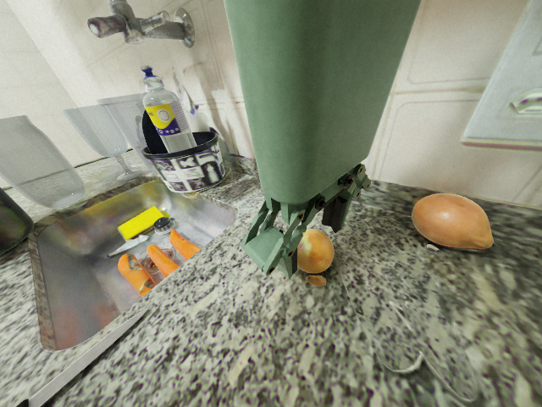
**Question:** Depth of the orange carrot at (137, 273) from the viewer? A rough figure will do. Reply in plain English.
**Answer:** About 14 inches.

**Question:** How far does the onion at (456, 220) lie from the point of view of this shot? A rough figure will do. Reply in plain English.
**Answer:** Close to 7 inches.

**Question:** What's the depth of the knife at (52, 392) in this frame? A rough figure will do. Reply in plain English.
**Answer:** I'd estimate 6 inches.

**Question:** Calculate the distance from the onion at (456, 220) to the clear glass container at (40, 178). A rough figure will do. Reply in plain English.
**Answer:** About 28 inches apart.

